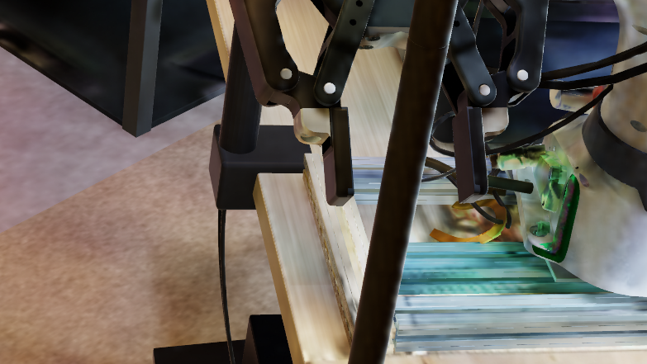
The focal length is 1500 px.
The spot at (x=459, y=324) has a depth from the camera of 4.3 feet.
distance from the spot at (x=428, y=354) to the spot at (x=615, y=259) is roughly 0.6 feet
distance from the spot at (x=495, y=288) to the spot at (x=459, y=324) is roughly 0.3 feet
